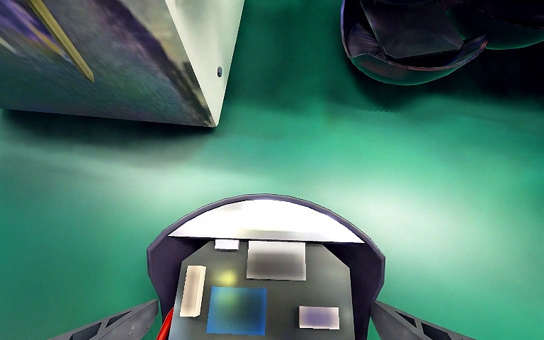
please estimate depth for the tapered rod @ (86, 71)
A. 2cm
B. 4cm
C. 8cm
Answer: C. 8cm
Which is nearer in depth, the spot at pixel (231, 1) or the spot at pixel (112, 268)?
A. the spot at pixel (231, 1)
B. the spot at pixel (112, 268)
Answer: B. the spot at pixel (112, 268)
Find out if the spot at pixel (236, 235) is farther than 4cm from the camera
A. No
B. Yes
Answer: B. Yes
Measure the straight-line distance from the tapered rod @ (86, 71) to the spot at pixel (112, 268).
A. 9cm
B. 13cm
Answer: A. 9cm
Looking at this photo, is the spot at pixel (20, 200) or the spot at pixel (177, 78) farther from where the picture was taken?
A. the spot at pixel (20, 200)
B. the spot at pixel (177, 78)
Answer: A. the spot at pixel (20, 200)
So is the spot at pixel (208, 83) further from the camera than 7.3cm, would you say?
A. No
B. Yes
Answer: B. Yes
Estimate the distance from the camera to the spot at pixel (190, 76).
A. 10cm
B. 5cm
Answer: A. 10cm
